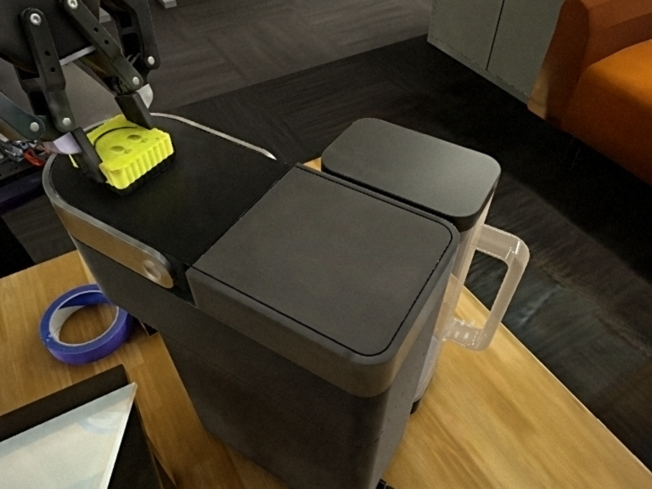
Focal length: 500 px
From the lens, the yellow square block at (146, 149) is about 336 mm away.
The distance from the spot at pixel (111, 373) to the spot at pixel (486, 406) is 397 mm.
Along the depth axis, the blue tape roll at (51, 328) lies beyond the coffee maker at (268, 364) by 284 mm.
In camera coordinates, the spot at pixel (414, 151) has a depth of 369 mm.
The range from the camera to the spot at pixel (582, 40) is 1659 mm.
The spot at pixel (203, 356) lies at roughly 374 mm from the camera.
